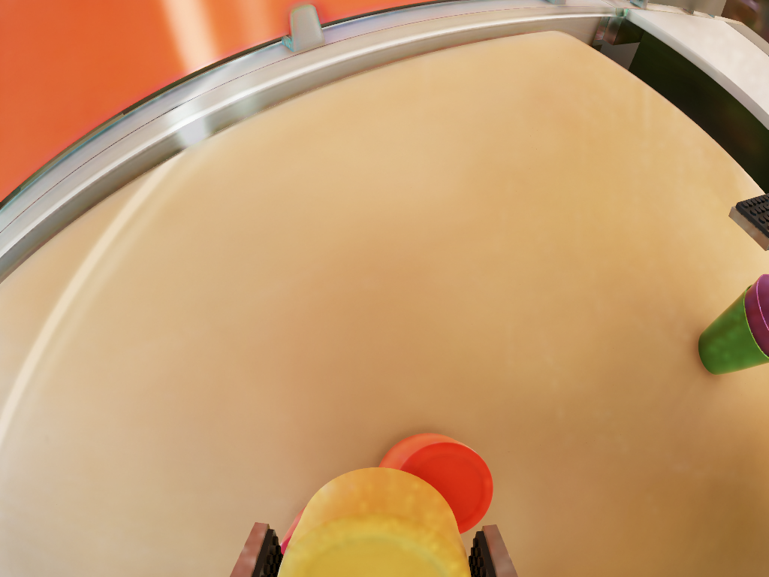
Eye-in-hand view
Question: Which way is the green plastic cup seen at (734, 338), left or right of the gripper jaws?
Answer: right

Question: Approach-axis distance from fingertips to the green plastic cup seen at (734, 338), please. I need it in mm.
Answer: 130 millimeters

